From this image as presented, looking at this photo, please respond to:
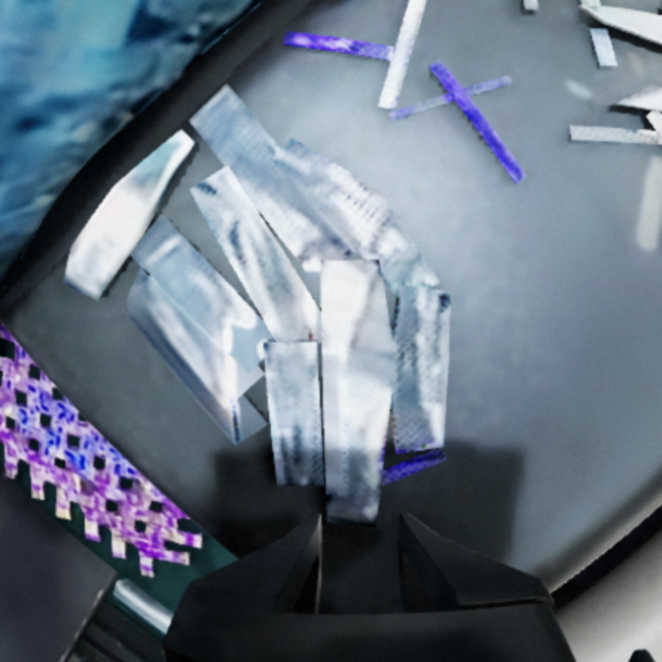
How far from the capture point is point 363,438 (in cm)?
14.9

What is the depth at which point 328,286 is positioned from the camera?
138mm

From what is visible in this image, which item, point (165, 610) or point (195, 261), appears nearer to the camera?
point (195, 261)

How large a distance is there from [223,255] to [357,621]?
0.351 feet

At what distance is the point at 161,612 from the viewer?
42.3cm

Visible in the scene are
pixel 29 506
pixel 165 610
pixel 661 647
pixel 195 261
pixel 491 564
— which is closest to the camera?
pixel 491 564

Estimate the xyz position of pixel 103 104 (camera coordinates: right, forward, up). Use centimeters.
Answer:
(-6.0, 11.3, 6.1)

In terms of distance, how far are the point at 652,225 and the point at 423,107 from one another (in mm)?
84

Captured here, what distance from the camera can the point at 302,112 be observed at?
0.441 ft

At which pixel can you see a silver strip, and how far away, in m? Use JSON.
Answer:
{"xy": [353, 286], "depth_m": 0.138}

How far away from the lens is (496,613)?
7.3cm

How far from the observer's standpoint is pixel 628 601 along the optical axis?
210 millimetres

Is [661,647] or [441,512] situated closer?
[441,512]

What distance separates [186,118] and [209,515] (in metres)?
0.132

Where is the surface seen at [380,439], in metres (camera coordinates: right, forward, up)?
(0.015, 0.149, -0.033)

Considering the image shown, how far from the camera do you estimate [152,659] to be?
1.366ft

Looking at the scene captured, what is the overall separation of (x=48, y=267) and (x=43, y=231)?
0.48 inches

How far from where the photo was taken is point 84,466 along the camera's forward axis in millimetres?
389
